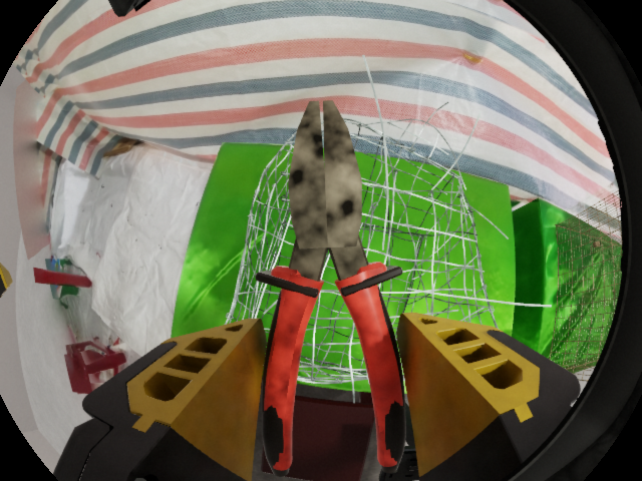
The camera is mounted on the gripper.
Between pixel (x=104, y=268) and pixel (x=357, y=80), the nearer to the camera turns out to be pixel (x=357, y=80).
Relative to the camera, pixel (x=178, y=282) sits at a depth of 85 cm.
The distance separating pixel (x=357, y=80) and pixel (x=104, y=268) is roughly 134 cm.
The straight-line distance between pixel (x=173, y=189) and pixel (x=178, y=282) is 39 cm.
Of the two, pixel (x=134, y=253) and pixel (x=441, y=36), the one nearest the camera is pixel (x=441, y=36).
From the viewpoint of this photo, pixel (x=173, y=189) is 91 cm away.
